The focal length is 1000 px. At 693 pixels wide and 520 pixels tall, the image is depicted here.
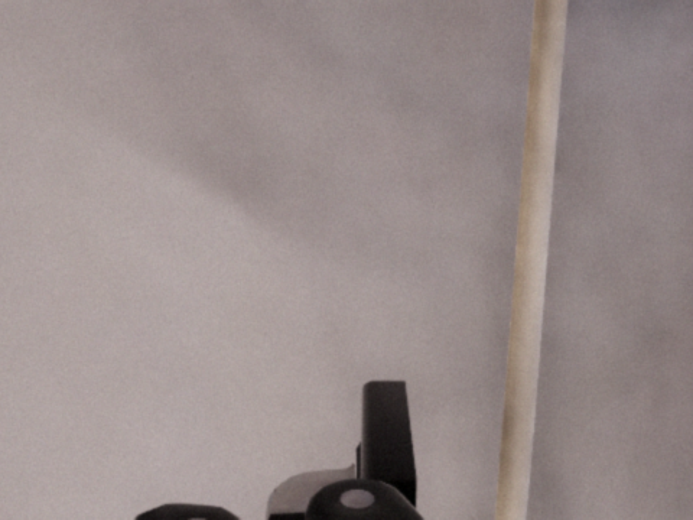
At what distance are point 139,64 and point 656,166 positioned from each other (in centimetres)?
11.2

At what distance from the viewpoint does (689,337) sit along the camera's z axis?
20.0 cm

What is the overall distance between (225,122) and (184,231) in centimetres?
2.5

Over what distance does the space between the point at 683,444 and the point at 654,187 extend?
5.2 cm

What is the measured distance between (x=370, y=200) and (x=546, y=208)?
61mm

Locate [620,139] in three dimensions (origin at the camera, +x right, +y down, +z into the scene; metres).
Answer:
(0.057, -0.025, 0.207)

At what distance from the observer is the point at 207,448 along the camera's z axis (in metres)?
0.203

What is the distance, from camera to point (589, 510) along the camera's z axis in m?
0.196

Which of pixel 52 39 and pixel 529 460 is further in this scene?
pixel 52 39

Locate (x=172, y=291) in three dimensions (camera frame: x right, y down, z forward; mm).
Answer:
(-36, 6, 208)

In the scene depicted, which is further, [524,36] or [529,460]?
[524,36]

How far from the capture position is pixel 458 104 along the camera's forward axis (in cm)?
21.0

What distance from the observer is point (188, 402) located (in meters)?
0.205

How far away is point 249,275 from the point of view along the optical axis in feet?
0.681

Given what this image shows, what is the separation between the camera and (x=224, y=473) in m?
0.202

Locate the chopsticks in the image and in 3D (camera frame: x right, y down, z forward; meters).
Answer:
(527, 348), at (0.029, 0.014, 0.157)

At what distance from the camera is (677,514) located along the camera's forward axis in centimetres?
19.5
